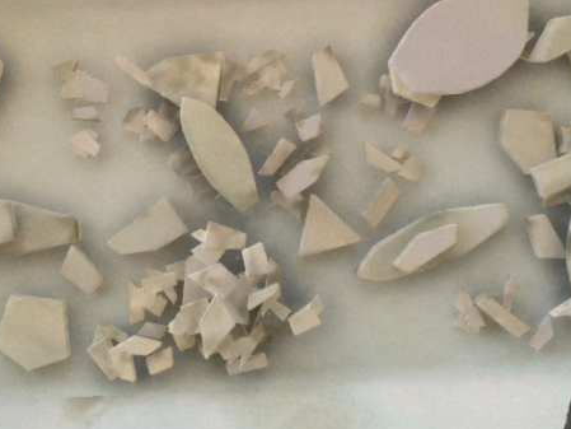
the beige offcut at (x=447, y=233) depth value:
19.0 cm
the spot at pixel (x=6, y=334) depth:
18.2 cm
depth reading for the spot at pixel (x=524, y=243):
20.0 cm
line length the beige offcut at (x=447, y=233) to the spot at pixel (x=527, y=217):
2.6 cm
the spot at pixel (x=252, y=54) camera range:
19.0 cm
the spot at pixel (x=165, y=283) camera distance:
18.7 cm
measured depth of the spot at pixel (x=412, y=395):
19.2 cm
